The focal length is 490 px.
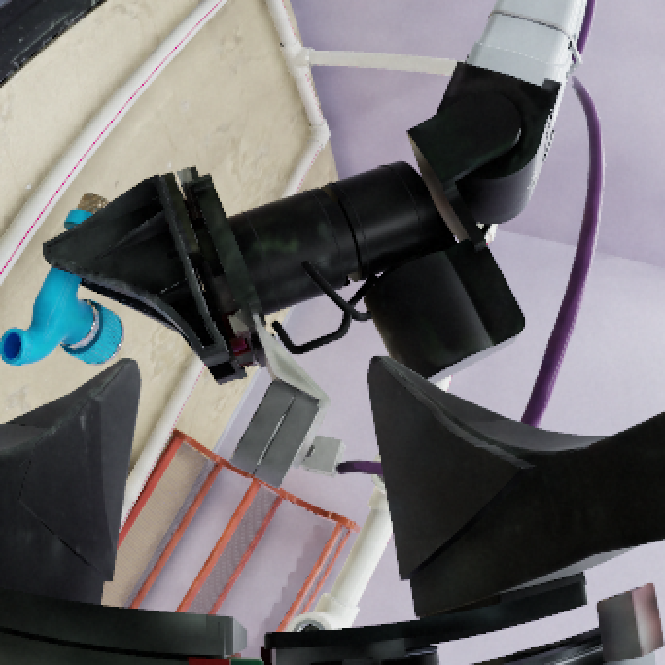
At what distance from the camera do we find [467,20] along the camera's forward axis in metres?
0.67

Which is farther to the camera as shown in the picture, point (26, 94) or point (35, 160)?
point (35, 160)

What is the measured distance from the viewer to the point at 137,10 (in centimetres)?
43.3

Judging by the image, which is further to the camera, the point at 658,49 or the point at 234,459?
the point at 658,49

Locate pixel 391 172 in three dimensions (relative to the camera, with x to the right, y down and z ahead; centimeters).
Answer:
(3.3, -8.5, 24.9)

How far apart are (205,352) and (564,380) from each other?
83.4cm

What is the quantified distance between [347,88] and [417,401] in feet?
3.02

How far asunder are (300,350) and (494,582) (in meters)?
0.16

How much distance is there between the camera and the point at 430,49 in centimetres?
74.4

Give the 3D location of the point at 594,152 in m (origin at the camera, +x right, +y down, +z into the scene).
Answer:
(0.106, -0.067, 0.165)

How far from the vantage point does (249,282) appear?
0.21m

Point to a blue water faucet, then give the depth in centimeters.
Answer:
[80,339], 25.4 centimeters

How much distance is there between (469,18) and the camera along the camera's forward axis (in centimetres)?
66.4

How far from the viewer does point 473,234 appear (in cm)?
22.6

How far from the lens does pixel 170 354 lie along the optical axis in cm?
67.7

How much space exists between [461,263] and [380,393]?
0.382 ft

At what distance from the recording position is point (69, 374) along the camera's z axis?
50.6 centimetres
